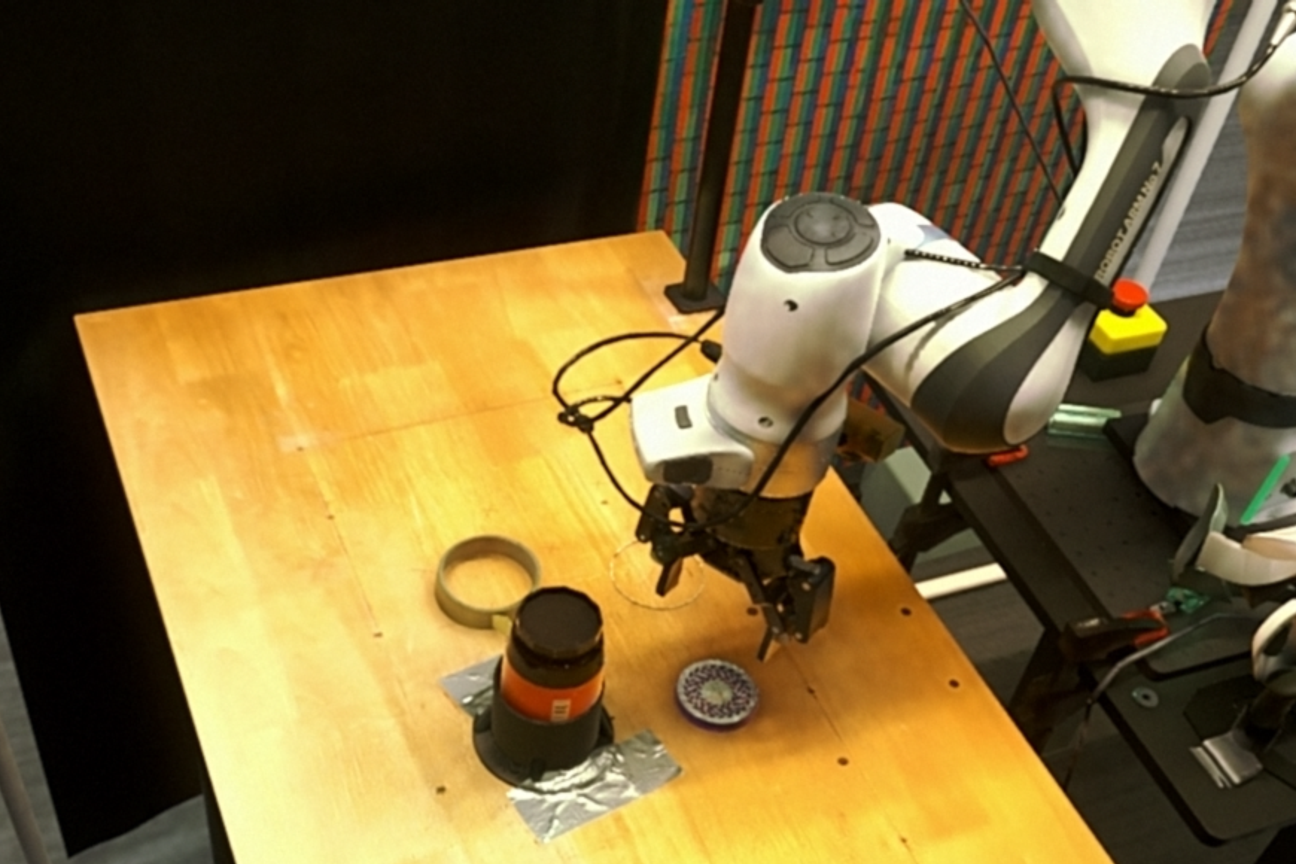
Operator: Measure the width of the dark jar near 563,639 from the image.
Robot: approximately 70 millimetres
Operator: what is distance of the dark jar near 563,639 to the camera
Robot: approximately 1038 millimetres
